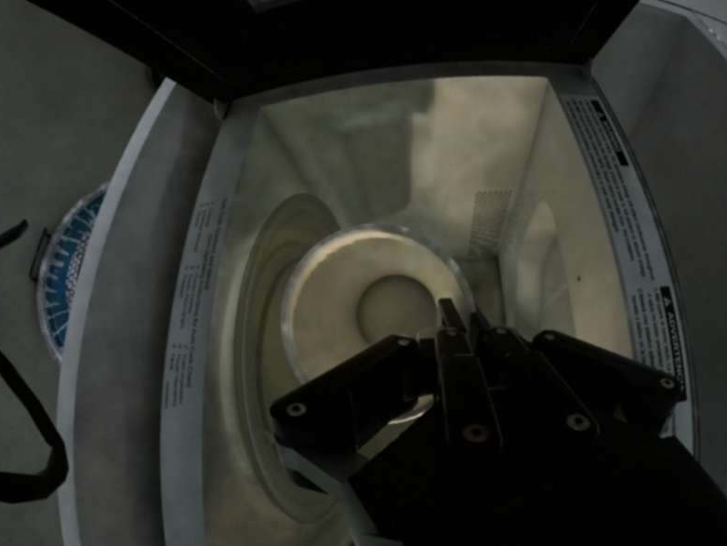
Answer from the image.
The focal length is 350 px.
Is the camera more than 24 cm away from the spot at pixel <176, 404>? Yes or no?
no
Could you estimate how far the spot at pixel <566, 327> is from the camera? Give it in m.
Roughly 0.245 m.
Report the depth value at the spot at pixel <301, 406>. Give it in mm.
Roughly 84 mm from the viewpoint.
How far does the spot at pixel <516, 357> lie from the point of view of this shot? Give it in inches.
That's 3.7 in.
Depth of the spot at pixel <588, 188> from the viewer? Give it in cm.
I'd estimate 14.8 cm.
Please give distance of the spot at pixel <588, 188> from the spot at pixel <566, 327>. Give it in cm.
Straight line: 14.1 cm.
